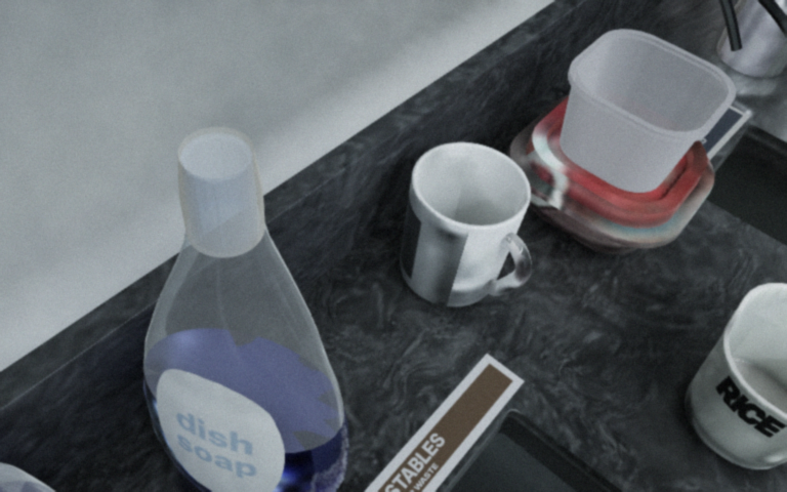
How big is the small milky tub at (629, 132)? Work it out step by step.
True span ≈ 12.1 cm
Edges: (597, 176), (673, 45)
Apparent span = √((673 - 597)² + (176 - 45)²) = 151 px
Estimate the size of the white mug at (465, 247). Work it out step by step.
True span ≈ 12.0 cm
Edges: (465, 142), (465, 305)
Apparent span = 305 - 142 = 163 px
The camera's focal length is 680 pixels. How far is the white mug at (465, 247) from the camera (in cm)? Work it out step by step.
Distance from the camera = focal length × true span / apparent span = 680 × 12.0 / 163 = 50.1 cm
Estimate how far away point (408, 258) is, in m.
0.50
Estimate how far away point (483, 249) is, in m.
0.46
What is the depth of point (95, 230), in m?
0.33
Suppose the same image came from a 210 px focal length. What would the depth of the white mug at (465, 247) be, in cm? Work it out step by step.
Distance from the camera = focal length × true span / apparent span = 210 × 12.0 / 163 = 15.5 cm
